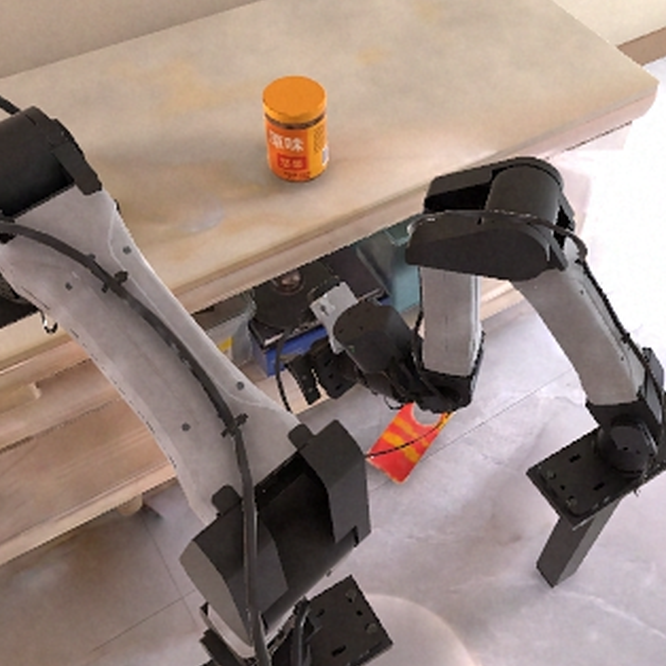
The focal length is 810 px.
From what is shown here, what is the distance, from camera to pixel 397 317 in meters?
0.87

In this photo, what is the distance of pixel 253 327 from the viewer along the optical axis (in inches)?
49.03

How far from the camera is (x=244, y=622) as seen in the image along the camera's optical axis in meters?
0.42

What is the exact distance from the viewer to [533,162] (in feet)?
2.22

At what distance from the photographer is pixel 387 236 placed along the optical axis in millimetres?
1216

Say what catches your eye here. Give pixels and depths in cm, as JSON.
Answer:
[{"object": "orange nut jar", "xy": [289, 162], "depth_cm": 99.6}]

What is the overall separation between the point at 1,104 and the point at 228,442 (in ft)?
0.97

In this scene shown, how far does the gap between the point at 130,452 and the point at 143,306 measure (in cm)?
78.0

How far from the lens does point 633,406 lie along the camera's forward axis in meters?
0.78

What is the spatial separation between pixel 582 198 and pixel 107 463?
0.83 meters

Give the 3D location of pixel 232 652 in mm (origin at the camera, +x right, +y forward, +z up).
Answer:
(-82, 683, -263)

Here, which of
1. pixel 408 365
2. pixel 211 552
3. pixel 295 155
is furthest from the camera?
pixel 295 155

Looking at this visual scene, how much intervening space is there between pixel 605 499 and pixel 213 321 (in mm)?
595

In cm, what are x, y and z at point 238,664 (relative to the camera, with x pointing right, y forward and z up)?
(-7.7, 68.3, -27.4)

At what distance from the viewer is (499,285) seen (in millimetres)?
1350

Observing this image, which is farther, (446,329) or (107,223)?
(446,329)

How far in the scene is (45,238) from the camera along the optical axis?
39.4 cm
